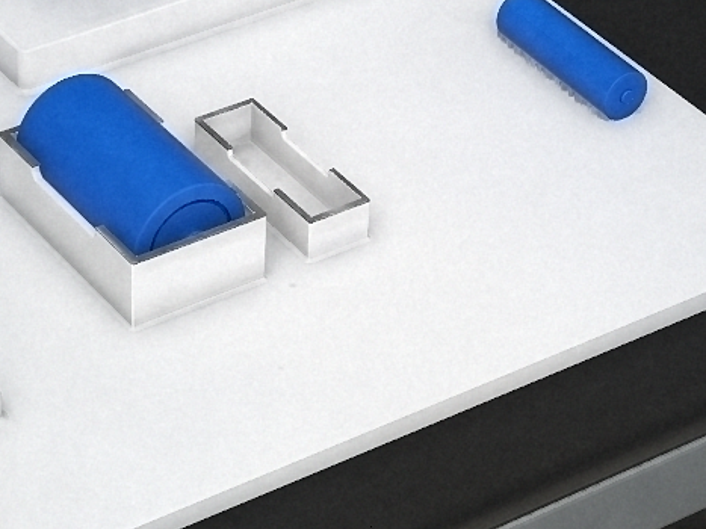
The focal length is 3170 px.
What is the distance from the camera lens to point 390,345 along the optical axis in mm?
776

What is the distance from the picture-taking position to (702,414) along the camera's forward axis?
2.525ft

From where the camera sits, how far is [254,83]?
0.87 meters

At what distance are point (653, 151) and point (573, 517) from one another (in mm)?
136

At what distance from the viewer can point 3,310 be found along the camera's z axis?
2.563 feet

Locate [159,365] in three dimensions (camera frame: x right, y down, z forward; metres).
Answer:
(-0.047, 0.024, 0.767)

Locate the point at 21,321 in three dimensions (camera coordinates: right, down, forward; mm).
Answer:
(-81, 14, 778)

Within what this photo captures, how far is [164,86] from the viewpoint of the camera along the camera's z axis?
86.4 centimetres

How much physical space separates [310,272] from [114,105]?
65 mm

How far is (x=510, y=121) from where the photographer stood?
2.810ft

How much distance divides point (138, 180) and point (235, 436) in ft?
0.23

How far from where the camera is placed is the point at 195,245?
77.5 centimetres

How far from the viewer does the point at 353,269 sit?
800 mm

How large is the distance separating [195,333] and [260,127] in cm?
8.1

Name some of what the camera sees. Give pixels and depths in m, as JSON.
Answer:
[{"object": "narrow blue cylinder", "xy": [614, 76], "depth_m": 0.851}, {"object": "wide blue cylinder", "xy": [150, 213], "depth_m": 0.767}]
